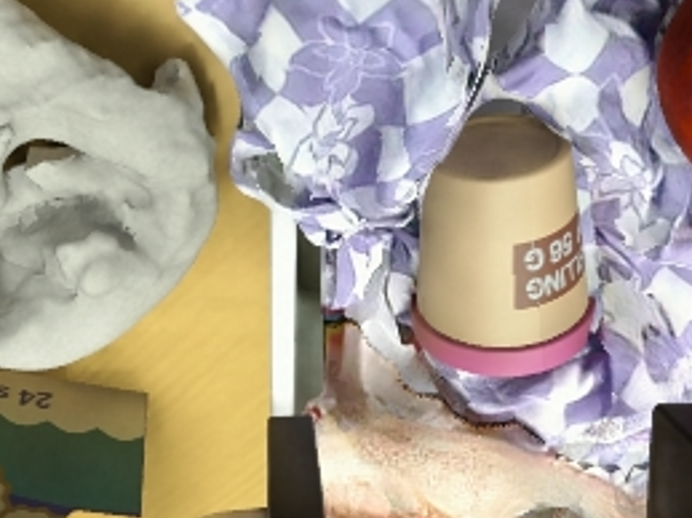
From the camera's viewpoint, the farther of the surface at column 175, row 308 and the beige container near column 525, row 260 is the surface at column 175, row 308.
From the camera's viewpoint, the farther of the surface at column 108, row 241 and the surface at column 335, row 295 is the surface at column 108, row 241.
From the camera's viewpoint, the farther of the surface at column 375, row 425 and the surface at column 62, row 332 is the surface at column 62, row 332.
